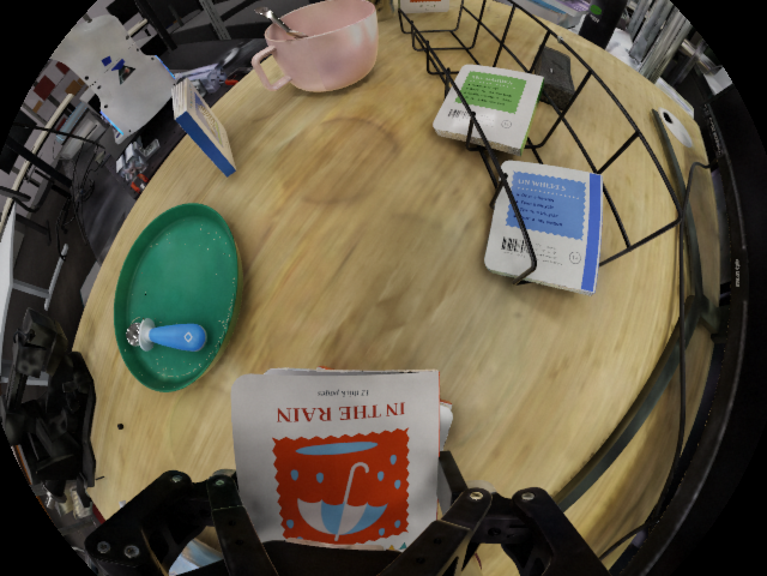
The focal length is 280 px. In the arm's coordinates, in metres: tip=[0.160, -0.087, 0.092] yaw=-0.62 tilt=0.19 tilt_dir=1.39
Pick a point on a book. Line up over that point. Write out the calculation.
Book: pixel (199, 124)
Going straight down, the gripper lands at: (363, 438)
Gap right in the image ≈ -0.150 m
Gap up in the image ≈ 0.246 m
Image right, in the arm's axes = (cos(yaw), sin(yaw)) = (cos(-0.62), sin(-0.62)) = (0.814, -0.581)
Image up, in the arm's axes = (-sin(yaw), cos(yaw)) = (0.581, 0.814)
Move = gap right × image right + gap up × image up = -0.150 × (0.814, -0.581) + 0.246 × (0.581, 0.814) = (0.021, 0.287) m
Target = tip + move = (0.160, -0.087) + (0.021, 0.287) = (0.181, 0.200) m
Length of the move = √(0.021² + 0.287²) = 0.288 m
Lined up before moving (within 0.02 m)? 0.288 ≥ 0.02, so no
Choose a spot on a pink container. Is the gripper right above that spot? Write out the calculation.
Pink container: pixel (330, 57)
Going straight down, the gripper lands at: (363, 438)
Gap right in the image ≈ -0.037 m
Gap up in the image ≈ 0.332 m
Image right, in the arm's axes = (cos(yaw), sin(yaw)) = (cos(-0.62), sin(-0.62)) = (0.814, -0.581)
Image up, in the arm's axes = (-sin(yaw), cos(yaw)) = (0.581, 0.814)
Move = gap right × image right + gap up × image up = -0.037 × (0.814, -0.581) + 0.332 × (0.581, 0.814) = (0.163, 0.292) m
Target = tip + move = (0.160, -0.087) + (0.163, 0.292) = (0.323, 0.205) m
Length of the move = √(0.163² + 0.292²) = 0.334 m
Lined up (within 0.02 m)? 0.334 ≥ 0.02, so no
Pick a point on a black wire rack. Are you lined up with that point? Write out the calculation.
Black wire rack: pixel (427, 51)
Going straight down, the gripper lands at: (363, 438)
Gap right in the image ≈ 0.064 m
Gap up in the image ≈ 0.369 m
Image right, in the arm's axes = (cos(yaw), sin(yaw)) = (cos(-0.62), sin(-0.62)) = (0.814, -0.581)
Image up, in the arm's axes = (-sin(yaw), cos(yaw)) = (0.581, 0.814)
Move = gap right × image right + gap up × image up = 0.064 × (0.814, -0.581) + 0.369 × (0.581, 0.814) = (0.266, 0.263) m
Target = tip + move = (0.160, -0.087) + (0.266, 0.263) = (0.426, 0.176) m
Length of the move = √(0.266² + 0.263²) = 0.374 m
Lined up (within 0.02 m)? 0.374 ≥ 0.02, so no
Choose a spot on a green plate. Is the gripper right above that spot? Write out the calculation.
Green plate: pixel (188, 282)
Going straight down, the gripper lands at: (363, 438)
Gap right in the image ≈ -0.177 m
Gap up in the image ≈ 0.115 m
Image right, in the arm's axes = (cos(yaw), sin(yaw)) = (cos(-0.62), sin(-0.62)) = (0.814, -0.581)
Image up, in the arm's axes = (-sin(yaw), cos(yaw)) = (0.581, 0.814)
Move = gap right × image right + gap up × image up = -0.177 × (0.814, -0.581) + 0.115 × (0.581, 0.814) = (-0.077, 0.196) m
Target = tip + move = (0.160, -0.087) + (-0.077, 0.196) = (0.083, 0.109) m
Length of the move = √((-0.077)² + 0.196²) = 0.211 m
Lined up (within 0.02 m)? 0.211 ≥ 0.02, so no
